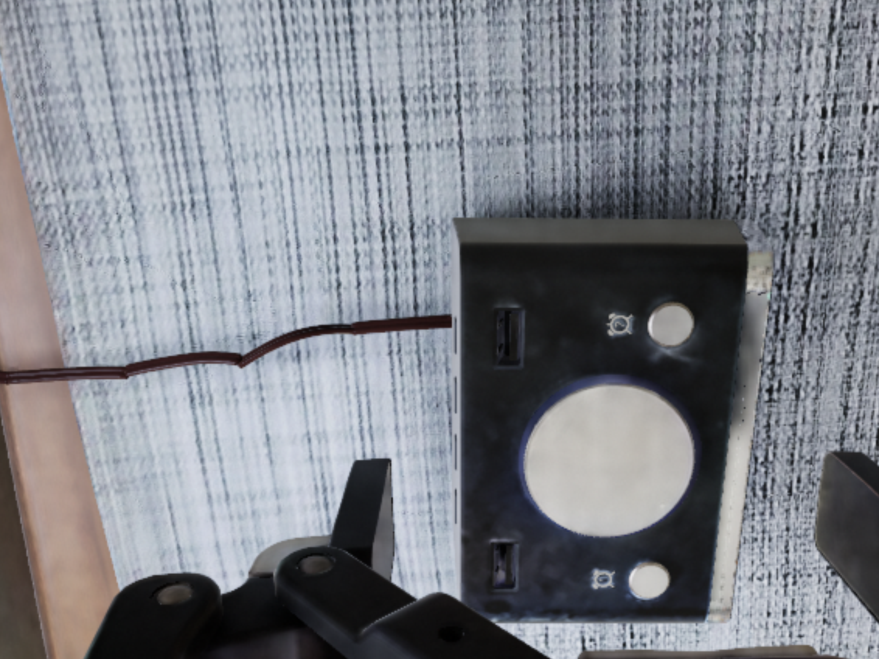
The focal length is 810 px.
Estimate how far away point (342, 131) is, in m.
0.229
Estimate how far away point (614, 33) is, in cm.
22.2
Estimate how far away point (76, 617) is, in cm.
28.1
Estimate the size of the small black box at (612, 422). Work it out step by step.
Physical size ≈ 10.1 cm
Opposite edges: (612, 219), (612, 622)
Size in pixels = 622 - 219 = 403 px
